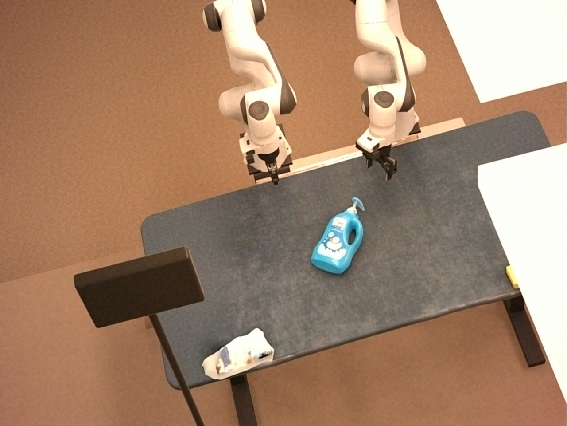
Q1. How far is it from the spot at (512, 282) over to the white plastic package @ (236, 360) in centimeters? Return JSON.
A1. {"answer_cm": 97}

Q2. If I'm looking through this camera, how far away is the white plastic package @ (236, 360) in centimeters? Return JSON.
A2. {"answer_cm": 391}

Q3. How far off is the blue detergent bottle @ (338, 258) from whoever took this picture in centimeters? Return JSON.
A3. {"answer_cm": 405}

